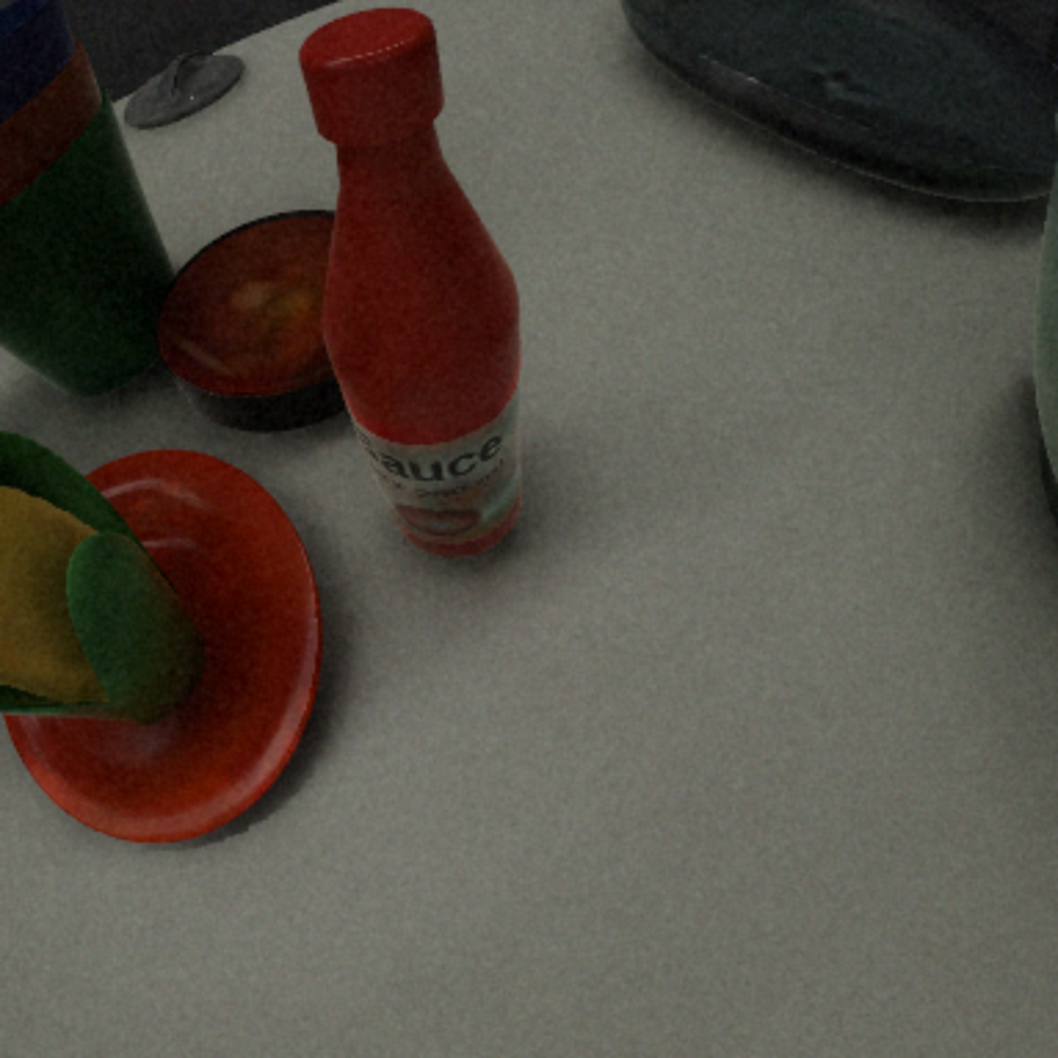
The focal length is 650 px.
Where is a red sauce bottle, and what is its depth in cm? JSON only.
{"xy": [440, 349], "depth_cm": 9.0}
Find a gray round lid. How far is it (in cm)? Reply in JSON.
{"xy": [208, 75], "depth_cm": 29.5}
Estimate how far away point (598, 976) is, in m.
0.100
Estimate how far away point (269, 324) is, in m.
0.166
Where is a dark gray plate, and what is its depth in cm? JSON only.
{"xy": [970, 87], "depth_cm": 23.6}
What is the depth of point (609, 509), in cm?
15.1
